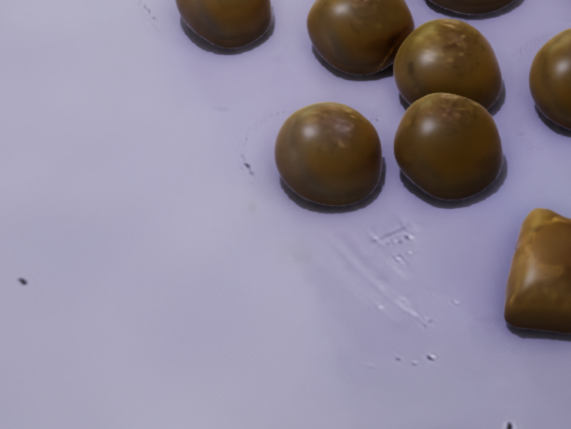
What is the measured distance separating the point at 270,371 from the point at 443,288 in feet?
0.358

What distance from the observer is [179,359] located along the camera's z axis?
1.027 meters

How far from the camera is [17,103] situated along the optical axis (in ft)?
3.808

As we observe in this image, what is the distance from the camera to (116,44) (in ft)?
3.915

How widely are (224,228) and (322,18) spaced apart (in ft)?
0.506

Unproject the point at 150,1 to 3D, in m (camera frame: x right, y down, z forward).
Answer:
(-0.085, -0.134, 1.219)

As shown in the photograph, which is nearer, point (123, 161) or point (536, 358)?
point (536, 358)

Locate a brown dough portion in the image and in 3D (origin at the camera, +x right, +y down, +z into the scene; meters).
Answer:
[568,300], at (0.149, 0.045, 1.019)

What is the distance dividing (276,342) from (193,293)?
58mm

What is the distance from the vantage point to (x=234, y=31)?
117.6 cm

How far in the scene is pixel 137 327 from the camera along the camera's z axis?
3.420 ft

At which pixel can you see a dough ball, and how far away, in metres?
(367,44), 1.155 metres

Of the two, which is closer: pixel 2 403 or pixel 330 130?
pixel 2 403

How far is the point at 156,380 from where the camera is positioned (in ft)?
3.341

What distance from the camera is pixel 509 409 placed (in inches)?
39.34

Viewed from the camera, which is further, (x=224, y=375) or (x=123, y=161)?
(x=123, y=161)

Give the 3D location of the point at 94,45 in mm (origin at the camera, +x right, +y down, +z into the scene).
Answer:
(-118, -104, 1193)

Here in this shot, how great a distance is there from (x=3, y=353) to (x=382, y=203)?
230 mm

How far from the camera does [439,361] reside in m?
1.022
